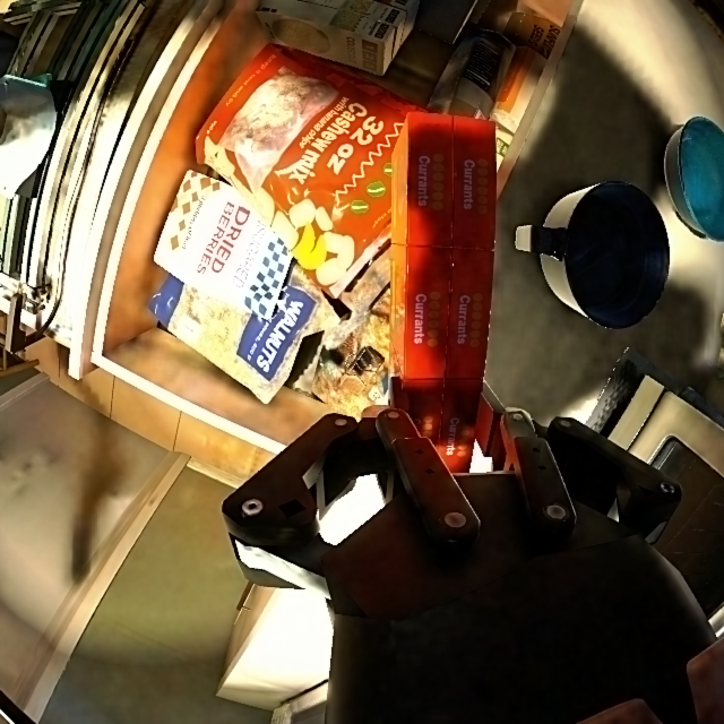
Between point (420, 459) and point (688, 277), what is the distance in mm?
369

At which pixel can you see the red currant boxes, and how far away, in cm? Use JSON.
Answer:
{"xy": [438, 244], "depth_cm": 12.8}

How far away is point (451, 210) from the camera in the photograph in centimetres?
12.4

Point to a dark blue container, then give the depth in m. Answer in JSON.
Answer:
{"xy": [619, 249], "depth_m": 0.238}

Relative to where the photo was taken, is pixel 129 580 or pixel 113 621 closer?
pixel 113 621

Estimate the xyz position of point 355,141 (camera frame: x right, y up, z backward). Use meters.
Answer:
(-0.006, 0.225, -0.317)

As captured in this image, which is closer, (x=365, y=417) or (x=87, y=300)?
(x=365, y=417)

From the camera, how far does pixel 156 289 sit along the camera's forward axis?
0.432m

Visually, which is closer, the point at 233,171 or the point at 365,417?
the point at 365,417

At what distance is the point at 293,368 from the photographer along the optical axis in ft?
1.639

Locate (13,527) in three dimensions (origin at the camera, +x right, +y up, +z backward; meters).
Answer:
(-1.115, -0.530, -0.654)

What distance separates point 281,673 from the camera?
0.493 m

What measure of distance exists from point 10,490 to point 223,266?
125.5cm

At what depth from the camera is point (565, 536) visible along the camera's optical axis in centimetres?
6.6

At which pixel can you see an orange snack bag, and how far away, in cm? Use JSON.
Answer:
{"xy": [321, 127], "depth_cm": 31.1}

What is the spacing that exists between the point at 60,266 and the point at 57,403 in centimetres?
131.8

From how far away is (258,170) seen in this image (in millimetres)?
326

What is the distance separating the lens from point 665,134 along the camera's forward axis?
0.200 metres

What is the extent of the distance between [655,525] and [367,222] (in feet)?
1.102

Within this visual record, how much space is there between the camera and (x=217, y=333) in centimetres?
42.4
